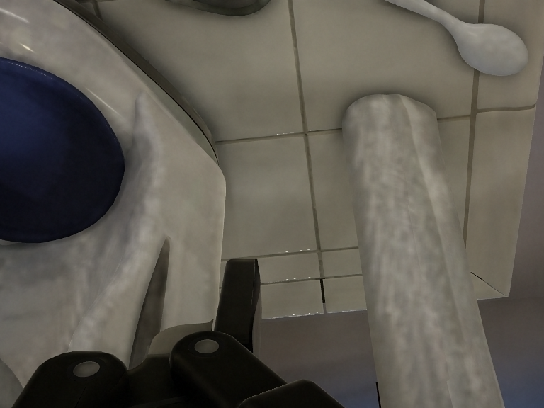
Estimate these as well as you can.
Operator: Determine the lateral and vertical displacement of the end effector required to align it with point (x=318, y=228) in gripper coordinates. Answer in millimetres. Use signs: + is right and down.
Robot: [-2, +117]
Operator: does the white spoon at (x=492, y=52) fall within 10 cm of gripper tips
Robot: No.
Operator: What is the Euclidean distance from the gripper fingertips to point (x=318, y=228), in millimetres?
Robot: 358
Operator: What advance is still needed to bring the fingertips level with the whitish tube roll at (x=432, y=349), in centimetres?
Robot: 10.7
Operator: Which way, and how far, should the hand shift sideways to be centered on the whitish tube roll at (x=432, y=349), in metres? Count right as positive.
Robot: +0.033
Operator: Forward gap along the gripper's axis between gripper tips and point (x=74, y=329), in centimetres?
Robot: 18.3
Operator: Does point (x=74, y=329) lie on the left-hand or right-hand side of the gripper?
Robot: left
